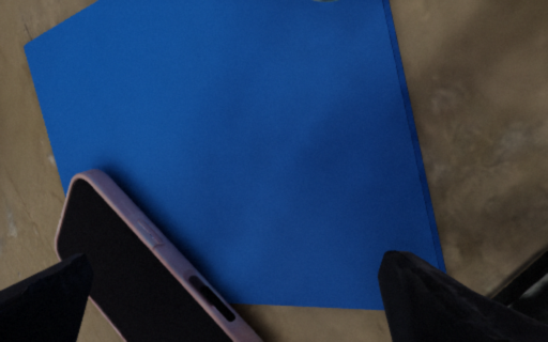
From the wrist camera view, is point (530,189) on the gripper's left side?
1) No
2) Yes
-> 1
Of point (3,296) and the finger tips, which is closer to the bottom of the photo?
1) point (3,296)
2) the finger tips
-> 1
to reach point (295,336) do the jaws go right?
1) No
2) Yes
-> 2
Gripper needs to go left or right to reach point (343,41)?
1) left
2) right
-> 2
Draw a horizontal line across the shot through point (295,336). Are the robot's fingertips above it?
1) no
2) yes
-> 2
